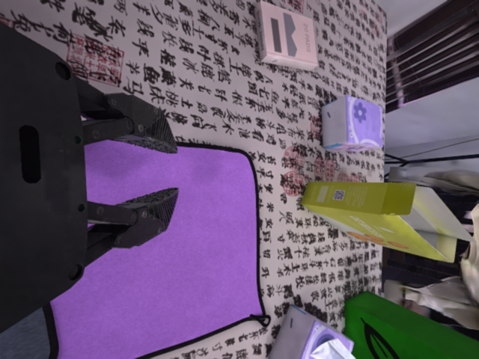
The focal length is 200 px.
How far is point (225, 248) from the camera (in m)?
0.31
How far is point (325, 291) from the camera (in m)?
0.42
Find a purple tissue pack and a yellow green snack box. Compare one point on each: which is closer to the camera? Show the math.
Purple tissue pack: pixel (350, 123), depth ≈ 37.7 cm
Yellow green snack box: pixel (389, 212), depth ≈ 25.7 cm
Comparison: 25.7 < 37.7
Closer: yellow green snack box
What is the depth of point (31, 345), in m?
0.20
